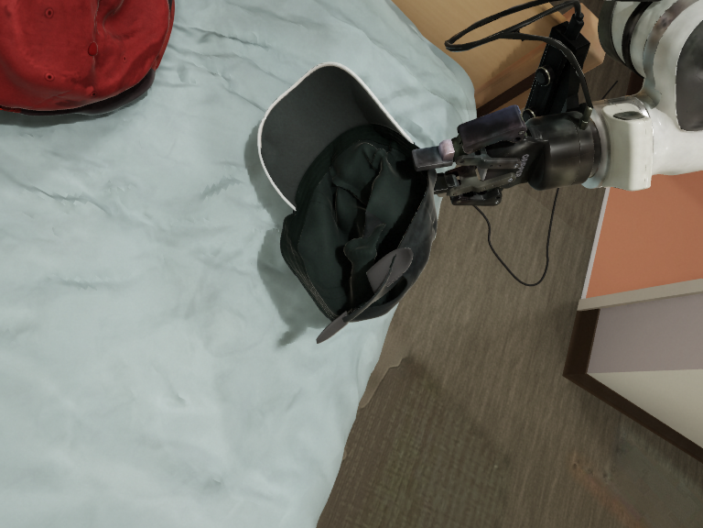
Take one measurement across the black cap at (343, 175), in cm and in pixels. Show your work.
Actual size ≈ 26.8 cm
Edge pixels: (303, 75), (395, 305)
Size in the image = sqrt((395 - 303)^2 + (305 - 75)^2) = 248 px
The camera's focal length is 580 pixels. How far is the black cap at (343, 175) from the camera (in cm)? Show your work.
Depth = focal length * actual size / size in the image = 580 * 26.8 / 248 = 62.7 cm
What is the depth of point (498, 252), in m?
1.974
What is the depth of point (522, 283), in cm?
199.3
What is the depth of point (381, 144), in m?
0.620
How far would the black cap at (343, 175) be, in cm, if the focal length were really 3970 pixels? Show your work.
Depth = focal length * actual size / size in the image = 3970 * 26.8 / 248 = 429.0 cm
